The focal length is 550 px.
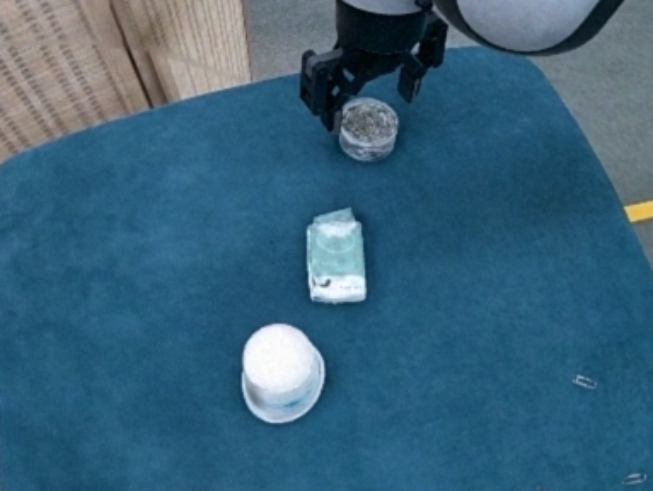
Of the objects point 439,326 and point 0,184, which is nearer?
point 439,326

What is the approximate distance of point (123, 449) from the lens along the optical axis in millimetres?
436

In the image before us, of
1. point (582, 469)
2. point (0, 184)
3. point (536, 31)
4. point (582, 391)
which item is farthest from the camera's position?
point (0, 184)

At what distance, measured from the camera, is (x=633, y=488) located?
1.399 feet

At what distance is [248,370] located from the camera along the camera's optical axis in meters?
0.394

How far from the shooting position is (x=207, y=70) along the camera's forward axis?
41.72 inches

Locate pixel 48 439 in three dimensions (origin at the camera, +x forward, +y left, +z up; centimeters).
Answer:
(43.6, 25.5, -17.5)

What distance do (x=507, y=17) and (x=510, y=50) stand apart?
2.6 centimetres

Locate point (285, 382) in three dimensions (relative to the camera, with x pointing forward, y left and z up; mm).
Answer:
(391, 29, -100)

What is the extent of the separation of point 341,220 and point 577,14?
1.058 ft

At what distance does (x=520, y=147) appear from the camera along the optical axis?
1.920 ft

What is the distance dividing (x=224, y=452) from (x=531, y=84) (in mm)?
543

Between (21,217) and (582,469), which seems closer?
(582,469)

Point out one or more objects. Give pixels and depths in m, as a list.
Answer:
- round container [348,147]: 0.559 m

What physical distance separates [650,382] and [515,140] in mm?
296

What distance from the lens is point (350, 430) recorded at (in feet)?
1.476

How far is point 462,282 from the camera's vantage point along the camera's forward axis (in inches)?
20.18

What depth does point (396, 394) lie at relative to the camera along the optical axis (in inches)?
18.29
